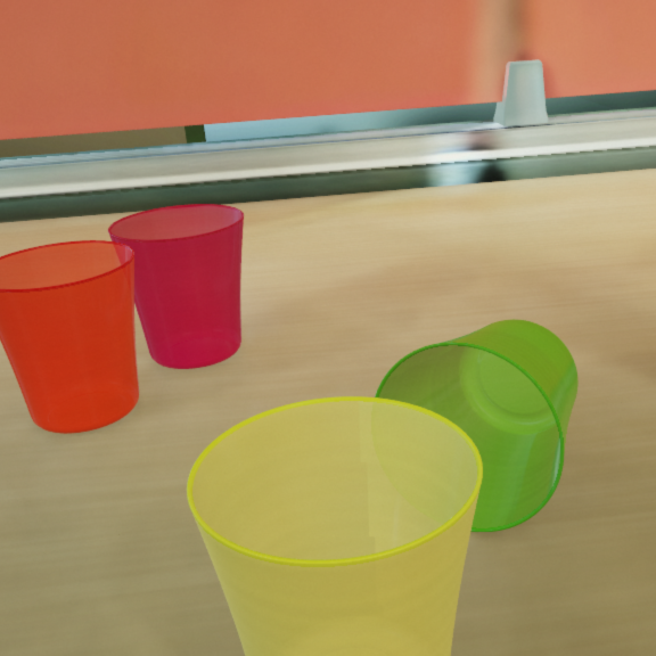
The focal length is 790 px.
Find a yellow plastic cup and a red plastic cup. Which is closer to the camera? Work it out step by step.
Yellow plastic cup: at (391, 539), depth ≈ 25.0 cm
Red plastic cup: at (63, 303), depth ≈ 36.1 cm
Depths: 25.0 < 36.1
Answer: yellow plastic cup
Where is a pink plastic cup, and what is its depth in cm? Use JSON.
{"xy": [205, 300], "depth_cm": 44.1}
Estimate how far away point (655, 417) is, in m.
0.380
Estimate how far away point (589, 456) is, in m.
0.352
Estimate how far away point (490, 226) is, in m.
0.699
